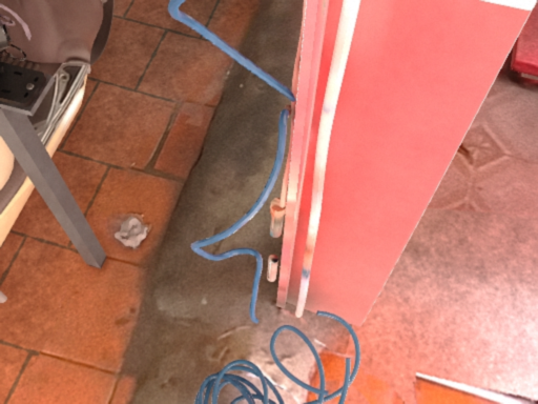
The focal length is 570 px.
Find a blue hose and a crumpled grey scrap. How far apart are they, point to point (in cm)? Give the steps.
Blue hose: pixel (281, 88), depth ~ 79.5 cm
Crumpled grey scrap: pixel (132, 226), depth ~ 167.8 cm
Gap in the image plane ~ 48.0 cm
Depth gap = 167.8 - 79.5 = 88.3 cm
Distance = sqrt(gap in the image plane**2 + depth gap**2) = sqrt(48.0**2 + 88.3**2) = 100.5 cm
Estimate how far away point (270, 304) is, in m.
1.521
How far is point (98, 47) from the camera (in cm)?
192.0
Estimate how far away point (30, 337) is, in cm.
151.7
